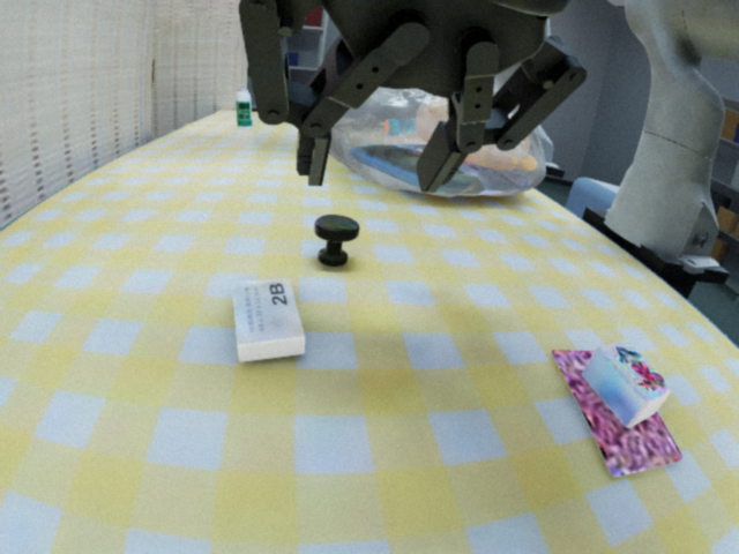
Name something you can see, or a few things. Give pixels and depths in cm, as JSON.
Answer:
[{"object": "small block", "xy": [614, 374], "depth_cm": 14.8}, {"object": "small black knob", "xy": [350, 231], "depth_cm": 22.9}, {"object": "pink patterned card", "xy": [607, 432], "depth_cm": 13.8}, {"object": "small white eraser", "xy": [261, 309], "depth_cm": 17.3}]

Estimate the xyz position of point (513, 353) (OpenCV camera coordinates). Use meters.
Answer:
(0.079, 0.042, 0.188)

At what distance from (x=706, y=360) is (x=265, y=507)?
315 mm

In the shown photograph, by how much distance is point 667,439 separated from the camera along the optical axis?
0.132 metres

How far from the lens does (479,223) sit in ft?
1.207

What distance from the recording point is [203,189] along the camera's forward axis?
35.1 cm

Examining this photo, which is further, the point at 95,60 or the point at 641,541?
the point at 95,60

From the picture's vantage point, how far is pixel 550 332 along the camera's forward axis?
0.687 feet

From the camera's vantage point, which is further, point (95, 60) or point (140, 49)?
point (140, 49)

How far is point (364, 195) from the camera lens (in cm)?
39.1

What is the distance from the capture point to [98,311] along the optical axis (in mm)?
165

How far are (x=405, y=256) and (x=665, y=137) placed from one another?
0.367 m

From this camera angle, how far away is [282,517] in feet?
0.321

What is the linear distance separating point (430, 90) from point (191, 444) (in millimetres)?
163

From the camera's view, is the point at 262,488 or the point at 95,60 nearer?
the point at 262,488

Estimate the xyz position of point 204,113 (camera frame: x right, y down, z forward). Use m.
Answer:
(-0.528, -0.524, 1.015)

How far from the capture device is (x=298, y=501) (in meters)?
0.104

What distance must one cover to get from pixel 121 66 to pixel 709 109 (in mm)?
837
